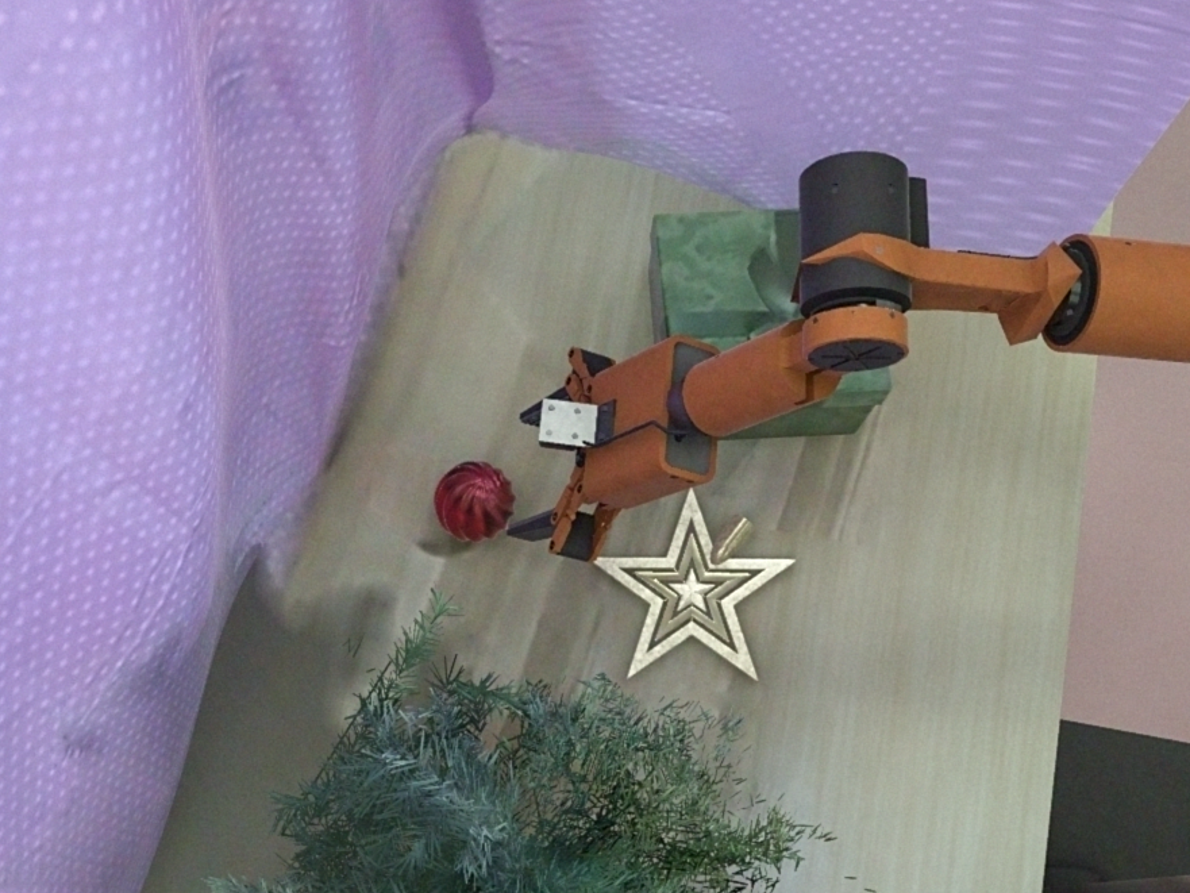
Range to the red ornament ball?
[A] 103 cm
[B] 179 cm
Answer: A
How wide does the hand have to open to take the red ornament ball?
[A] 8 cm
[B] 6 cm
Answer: B
